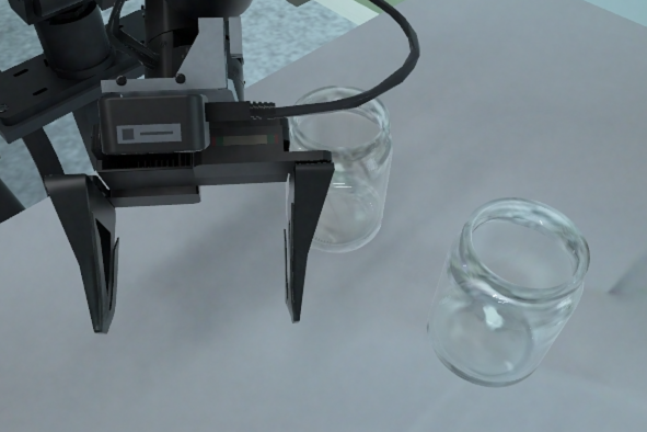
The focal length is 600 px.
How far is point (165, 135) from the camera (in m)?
0.238
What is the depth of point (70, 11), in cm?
54.1
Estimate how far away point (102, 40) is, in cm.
57.5
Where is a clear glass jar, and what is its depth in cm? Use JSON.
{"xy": [498, 314], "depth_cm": 33.1}
